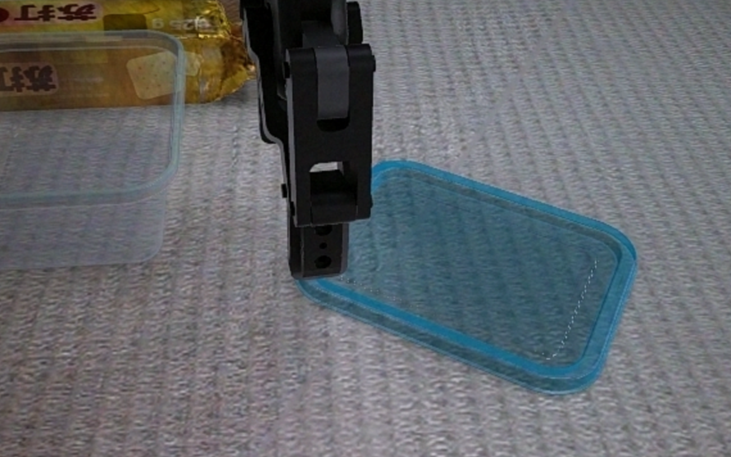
- the translucent blue rounded rectangle at (472,275) distance from lens (centimeters): 37.8
- line length the clear plastic container at (64,116) to the translucent blue rounded rectangle at (472,275) (centimeters): 24.2
- the clear plastic container at (64,116) depth (from camera) (centimeters): 44.8
